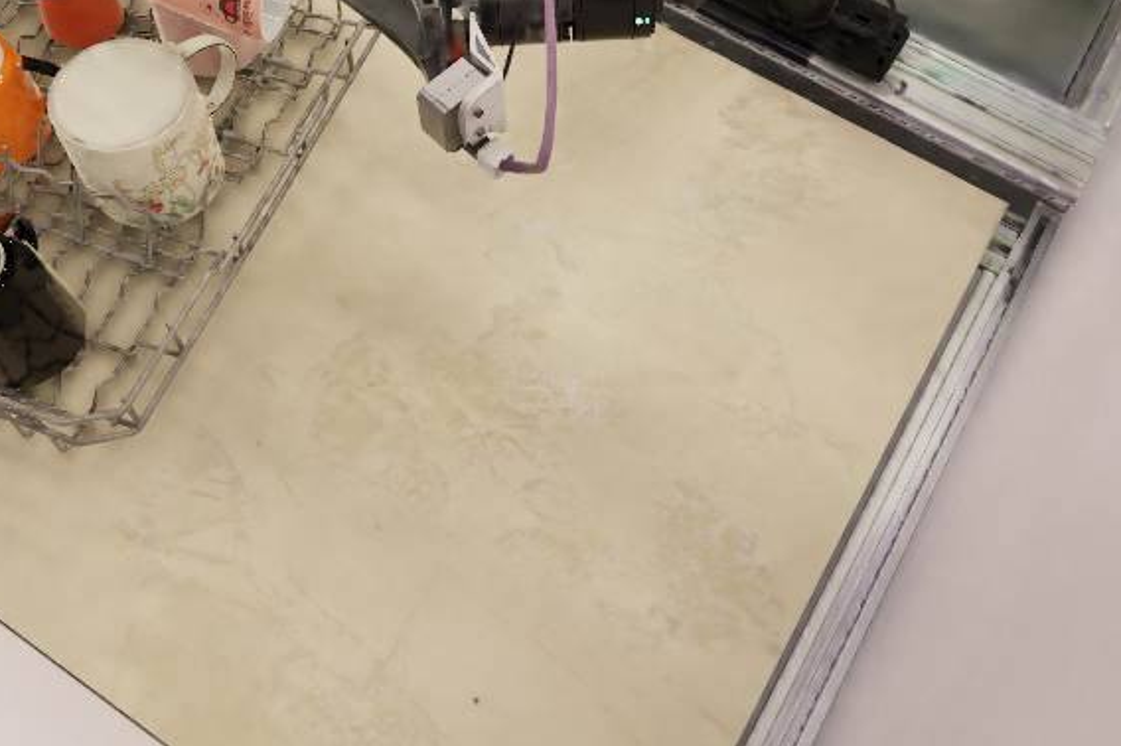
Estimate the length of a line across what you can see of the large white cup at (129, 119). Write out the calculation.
Physical size ~ 11.8 cm
Opposite edges: (47, 109), (214, 130)
Size in the image = sqrt((214 - 47)**2 + (130 - 109)**2) = 168 px
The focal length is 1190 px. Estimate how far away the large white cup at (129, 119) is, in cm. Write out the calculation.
Depth = focal length * physical size / size in the image = 1190 * 11.8 / 168 = 83.6 cm
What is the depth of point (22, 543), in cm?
80.7
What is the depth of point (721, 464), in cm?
87.4
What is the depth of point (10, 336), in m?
0.80
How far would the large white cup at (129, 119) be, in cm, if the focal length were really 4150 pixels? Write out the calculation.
Depth = focal length * physical size / size in the image = 4150 * 11.8 / 168 = 291.5 cm
